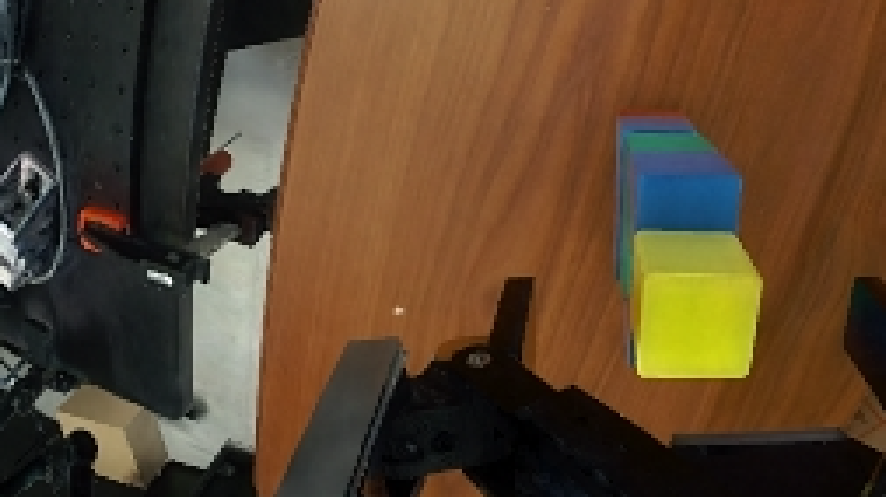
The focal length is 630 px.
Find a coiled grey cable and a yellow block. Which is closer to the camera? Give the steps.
Coiled grey cable: pixel (5, 50), depth ≈ 28.7 cm
Yellow block: pixel (670, 288), depth ≈ 14.3 cm
Comparison: 14.3 < 28.7
Closer to the camera: yellow block
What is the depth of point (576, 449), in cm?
8.4
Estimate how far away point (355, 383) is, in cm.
10.1
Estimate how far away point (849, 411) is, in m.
0.33
